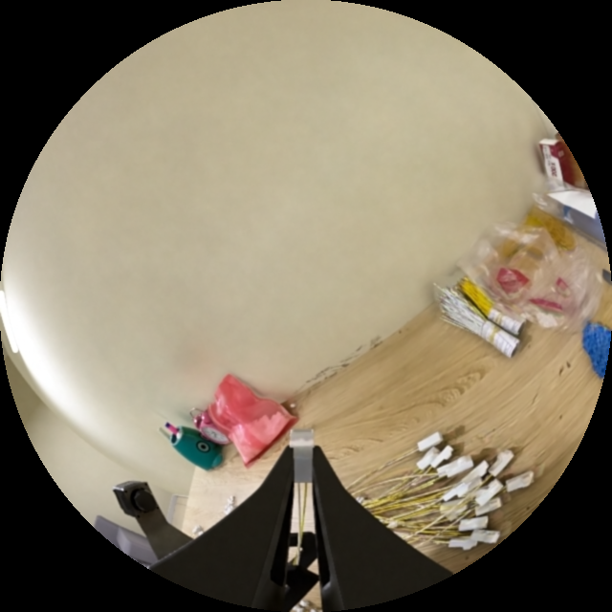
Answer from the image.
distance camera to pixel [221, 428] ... 353mm
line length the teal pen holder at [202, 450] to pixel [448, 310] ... 570mm
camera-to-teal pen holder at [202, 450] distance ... 373mm
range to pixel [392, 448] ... 195mm
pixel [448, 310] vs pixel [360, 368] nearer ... pixel [448, 310]
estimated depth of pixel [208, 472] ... 374mm
